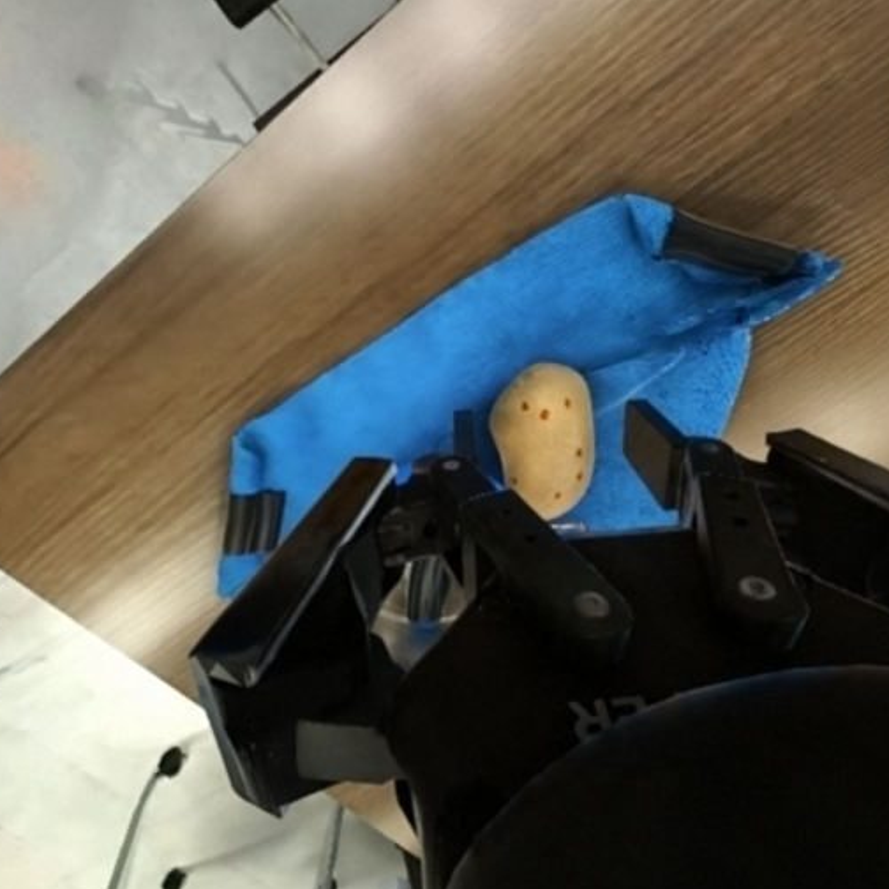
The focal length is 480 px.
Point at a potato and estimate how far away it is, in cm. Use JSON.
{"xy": [552, 429], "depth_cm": 16.5}
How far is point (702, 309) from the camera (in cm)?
18.9
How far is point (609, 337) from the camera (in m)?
0.19
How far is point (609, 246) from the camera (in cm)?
18.0
